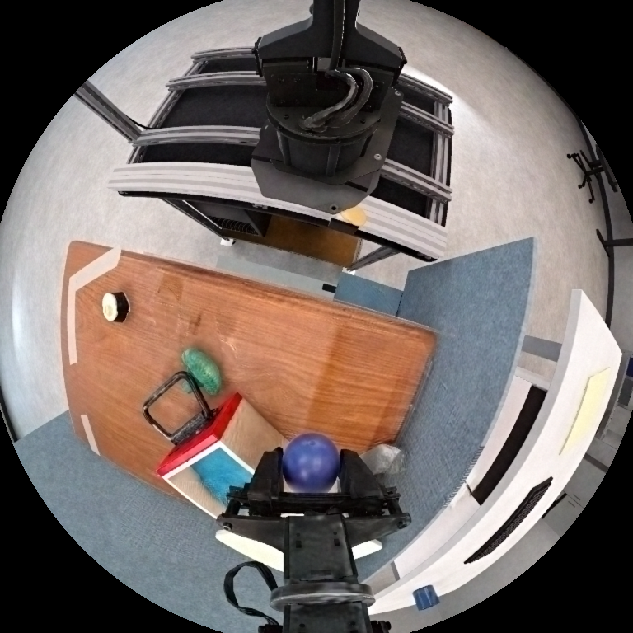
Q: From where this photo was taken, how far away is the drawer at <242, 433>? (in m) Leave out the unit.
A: 0.190
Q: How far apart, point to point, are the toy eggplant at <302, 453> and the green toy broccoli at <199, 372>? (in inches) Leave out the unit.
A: 5.8
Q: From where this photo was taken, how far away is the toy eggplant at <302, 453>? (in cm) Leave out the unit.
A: 11.6
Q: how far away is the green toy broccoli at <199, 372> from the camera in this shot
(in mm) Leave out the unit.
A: 209
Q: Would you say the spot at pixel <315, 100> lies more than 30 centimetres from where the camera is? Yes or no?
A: No
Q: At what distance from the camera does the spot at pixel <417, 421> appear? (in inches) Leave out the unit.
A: 9.8
